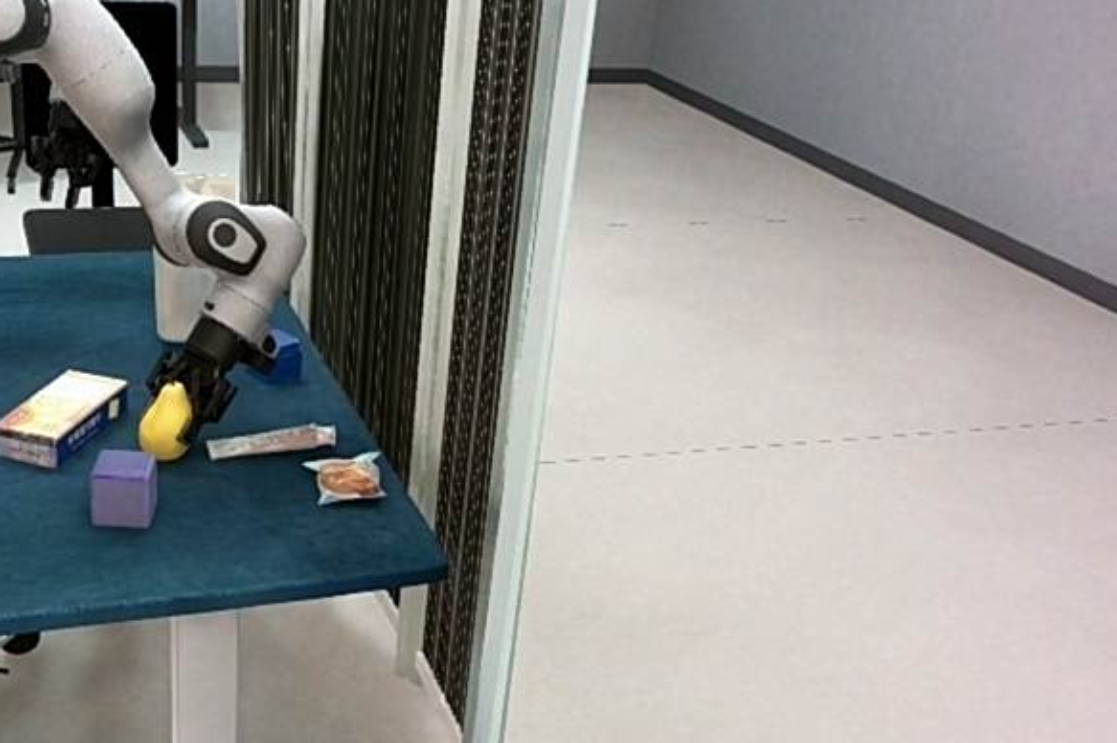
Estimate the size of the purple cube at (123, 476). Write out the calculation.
Physical size ≈ 9.7 cm
Edge pixels: (123, 450), (123, 526)
Size in the image = 526 − 450 = 76 px
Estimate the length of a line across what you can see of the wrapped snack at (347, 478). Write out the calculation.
Physical size ≈ 8.5 cm
Edge pixels: (318, 483), (379, 474)
Size in the image = √((379 − 318)² + (483 − 474)²) = 62 px
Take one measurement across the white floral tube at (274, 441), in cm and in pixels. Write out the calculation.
Physical size ≈ 15.3 cm
Edge pixels: (209, 452), (318, 435)
Size in the image = √((318 − 209)² + (452 − 435)²) = 110 px
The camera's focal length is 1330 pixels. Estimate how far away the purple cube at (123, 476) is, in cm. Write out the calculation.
Distance = focal length × physical size ÷ size in the image = 1330 × 9.7 ÷ 76 = 169.7 cm
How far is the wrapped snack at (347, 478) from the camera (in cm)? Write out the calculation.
Distance = focal length × physical size ÷ size in the image = 1330 × 8.5 ÷ 62 = 182.3 cm
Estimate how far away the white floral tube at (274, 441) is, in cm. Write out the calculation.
Distance = focal length × physical size ÷ size in the image = 1330 × 15.3 ÷ 110 = 185.0 cm
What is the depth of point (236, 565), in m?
1.60
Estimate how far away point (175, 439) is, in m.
1.80
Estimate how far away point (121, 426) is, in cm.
191.4
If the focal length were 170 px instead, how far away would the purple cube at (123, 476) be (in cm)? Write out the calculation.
Distance = focal length × physical size ÷ size in the image = 170 × 9.7 ÷ 76 = 21.7 cm
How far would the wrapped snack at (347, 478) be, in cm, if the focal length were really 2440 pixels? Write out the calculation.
Distance = focal length × physical size ÷ size in the image = 2440 × 8.5 ÷ 62 = 334.5 cm
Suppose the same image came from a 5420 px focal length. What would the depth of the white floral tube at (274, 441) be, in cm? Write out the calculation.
Distance = focal length × physical size ÷ size in the image = 5420 × 15.3 ÷ 110 = 753.9 cm
